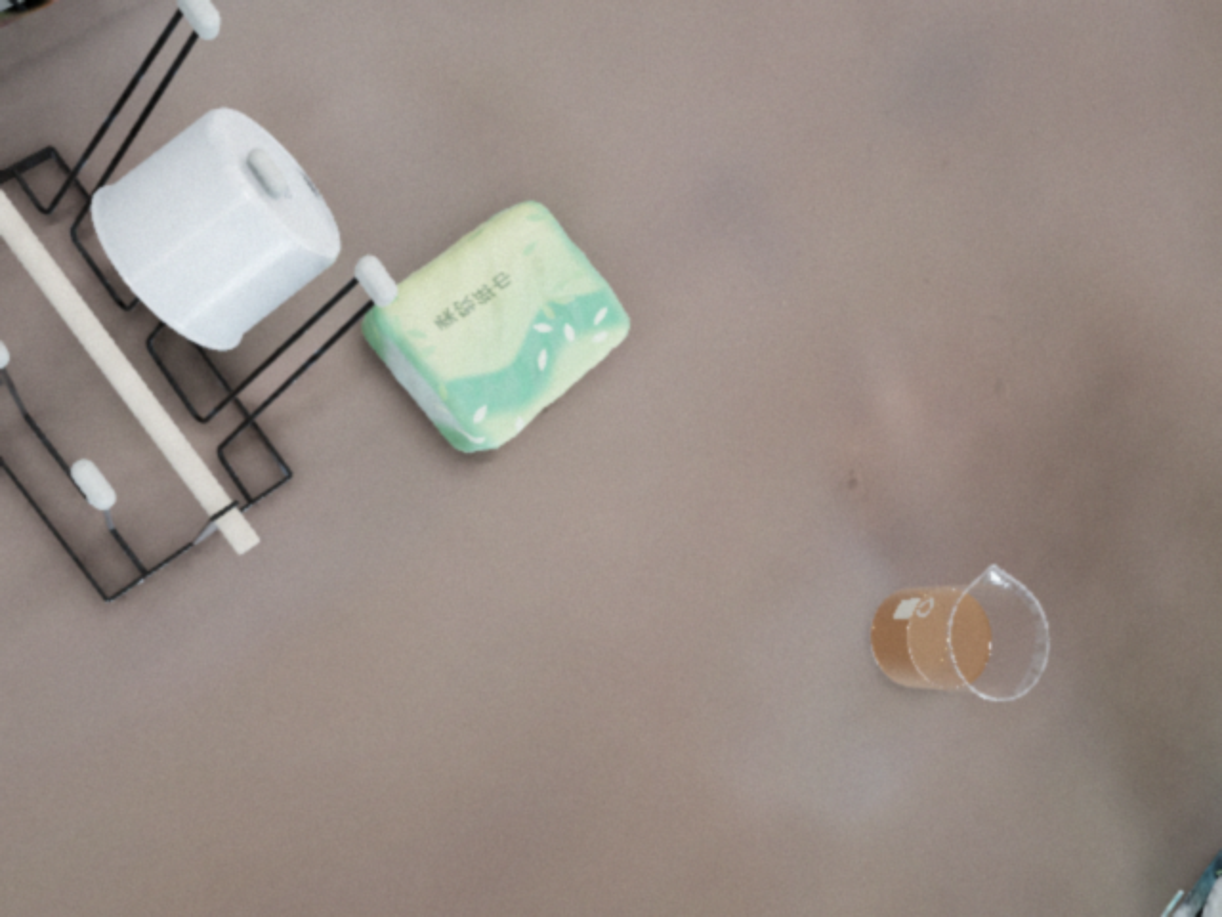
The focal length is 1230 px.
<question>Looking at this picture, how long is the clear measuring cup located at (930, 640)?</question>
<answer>That's around 11.5cm.</answer>
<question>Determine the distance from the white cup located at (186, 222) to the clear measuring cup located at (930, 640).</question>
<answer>Close to 50.8cm.</answer>
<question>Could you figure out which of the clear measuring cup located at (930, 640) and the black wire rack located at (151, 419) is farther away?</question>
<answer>The clear measuring cup lies farther out.</answer>
